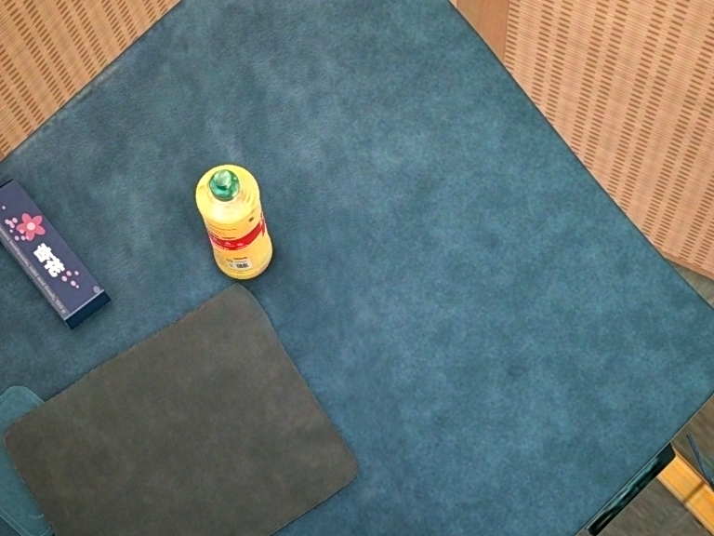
(1) the yellow dish soap bottle @ (248, 230) further than 4 feet from cam
Return a boolean.
Solution: True
(2) How far into the scene is pixel (642, 465), counting from the camera?
Solution: Around 6.2 feet.
(3) Range to pixel (629, 129)?
Solution: Around 7.6 feet.
(4) distance from camera to pixel (591, 326)?
Solution: Around 6.3 feet.
(5) i need the depth for the dark blue box @ (82, 290)
Solution: Around 6.3 feet.
(6) How far is the dark gray mat @ (151, 425) from where the picture was taken?
Solution: Around 6.2 feet.
